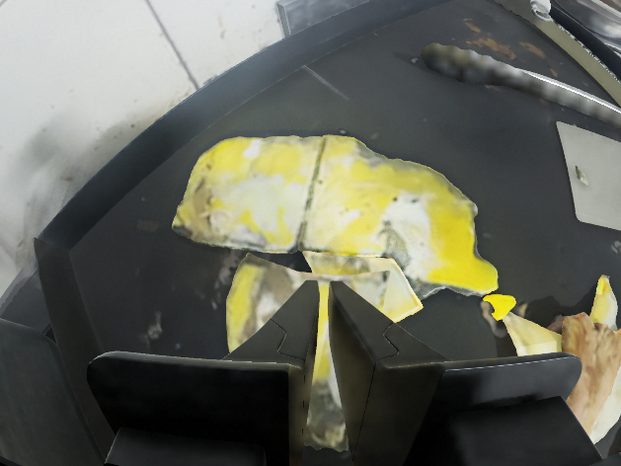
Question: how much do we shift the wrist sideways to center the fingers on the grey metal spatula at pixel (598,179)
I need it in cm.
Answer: 25.7 centimeters to the right

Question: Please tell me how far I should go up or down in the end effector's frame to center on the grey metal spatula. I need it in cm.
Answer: 3.6 centimeters up

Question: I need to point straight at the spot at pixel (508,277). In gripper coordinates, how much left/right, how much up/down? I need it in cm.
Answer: 13.7 centimeters to the right; 4.0 centimeters down

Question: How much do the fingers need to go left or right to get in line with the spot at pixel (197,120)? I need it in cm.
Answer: 10.1 centimeters to the left

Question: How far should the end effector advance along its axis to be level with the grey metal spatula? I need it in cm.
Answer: 12.4 centimeters

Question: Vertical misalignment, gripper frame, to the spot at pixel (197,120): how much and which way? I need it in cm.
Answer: 6.0 centimeters up

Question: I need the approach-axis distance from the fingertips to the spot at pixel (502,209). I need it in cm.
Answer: 11.7 centimeters

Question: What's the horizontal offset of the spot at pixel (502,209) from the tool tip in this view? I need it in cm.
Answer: 14.3 centimeters to the right

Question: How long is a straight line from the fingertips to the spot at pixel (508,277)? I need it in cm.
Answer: 16.5 centimeters

